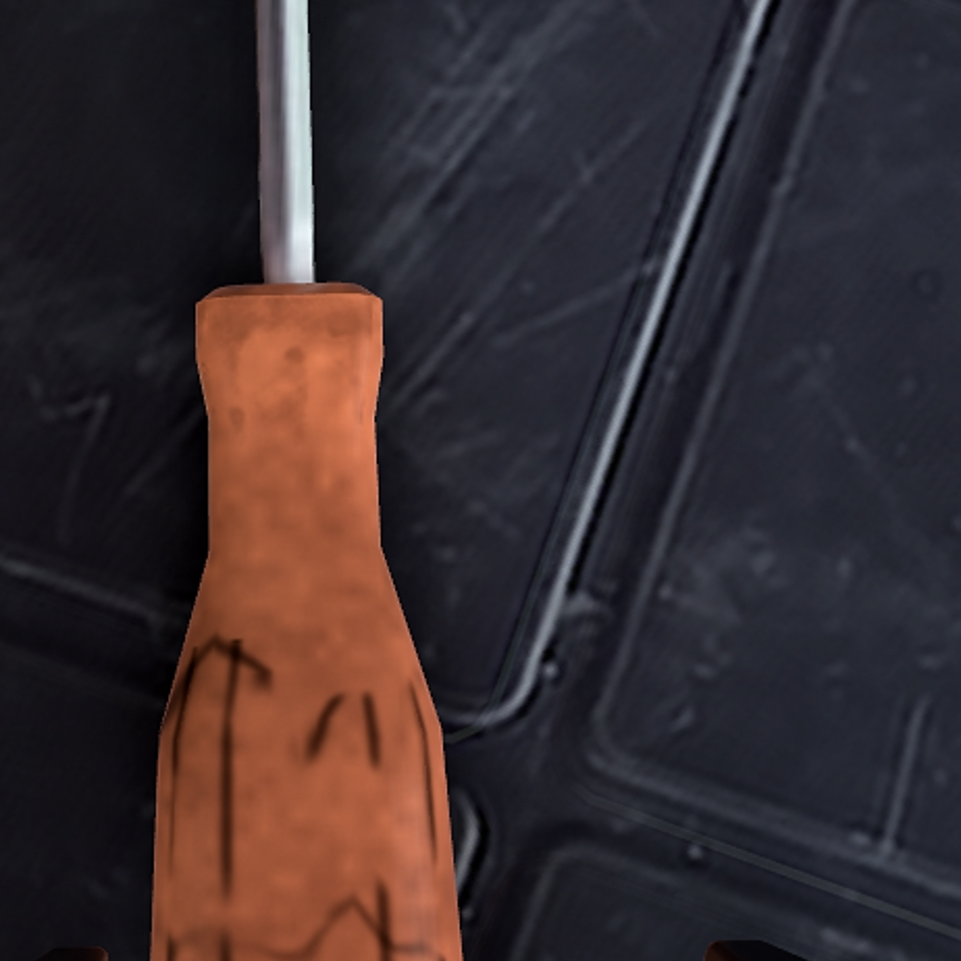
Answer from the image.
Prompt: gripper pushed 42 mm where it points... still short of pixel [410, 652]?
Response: Nope

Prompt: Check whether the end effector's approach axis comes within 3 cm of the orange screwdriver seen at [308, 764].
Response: Yep

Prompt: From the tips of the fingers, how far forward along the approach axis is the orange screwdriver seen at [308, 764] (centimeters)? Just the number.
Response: 2.4

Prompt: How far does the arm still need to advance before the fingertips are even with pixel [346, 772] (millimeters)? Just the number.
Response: 24

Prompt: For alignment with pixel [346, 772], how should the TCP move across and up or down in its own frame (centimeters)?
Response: left by 0.4; up by 1.1

